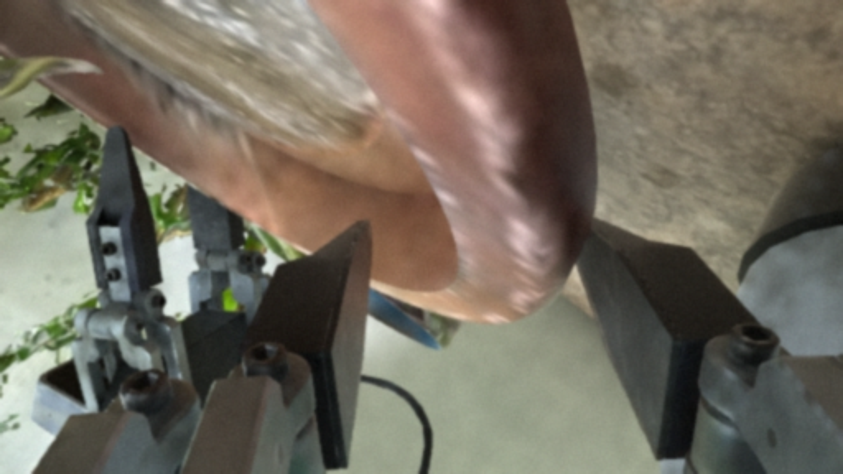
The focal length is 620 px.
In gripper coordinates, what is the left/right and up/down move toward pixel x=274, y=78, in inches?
2.0 in left, 1.0 in up
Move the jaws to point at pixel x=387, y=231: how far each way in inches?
0.8 in left, 0.9 in down
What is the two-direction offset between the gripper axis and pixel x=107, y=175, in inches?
5.0 in left, 0.8 in down
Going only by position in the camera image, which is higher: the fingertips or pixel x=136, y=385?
the fingertips
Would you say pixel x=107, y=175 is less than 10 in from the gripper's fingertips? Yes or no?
yes
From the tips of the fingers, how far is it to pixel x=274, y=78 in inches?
2.7 in
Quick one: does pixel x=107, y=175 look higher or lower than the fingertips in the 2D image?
higher
